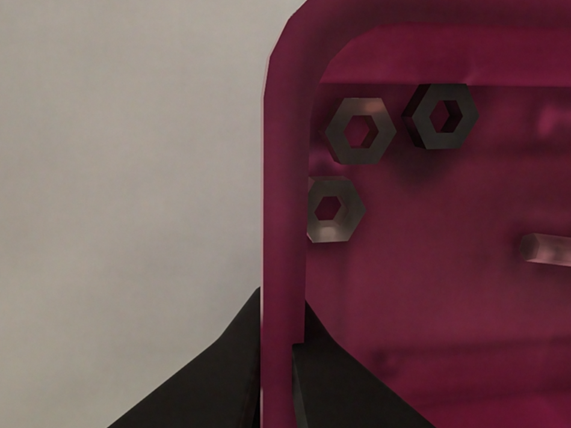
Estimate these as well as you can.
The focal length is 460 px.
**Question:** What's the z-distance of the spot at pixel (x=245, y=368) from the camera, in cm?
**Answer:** 6.8 cm

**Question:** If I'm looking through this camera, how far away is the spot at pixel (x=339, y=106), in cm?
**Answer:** 11.9 cm

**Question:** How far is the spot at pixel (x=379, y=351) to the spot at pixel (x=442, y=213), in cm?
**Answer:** 4.9 cm

